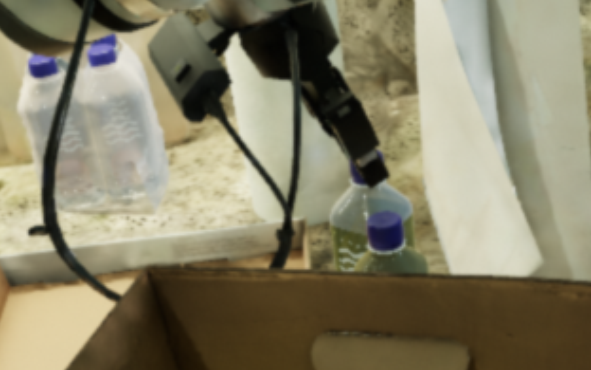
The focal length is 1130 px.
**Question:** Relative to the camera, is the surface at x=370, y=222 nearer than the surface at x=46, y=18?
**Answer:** no

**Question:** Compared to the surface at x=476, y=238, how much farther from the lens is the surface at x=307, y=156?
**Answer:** 20.5 centimeters

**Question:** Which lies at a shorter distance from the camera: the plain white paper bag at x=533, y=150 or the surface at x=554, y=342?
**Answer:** the surface at x=554, y=342

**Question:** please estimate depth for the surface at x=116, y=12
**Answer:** 75.7 centimeters

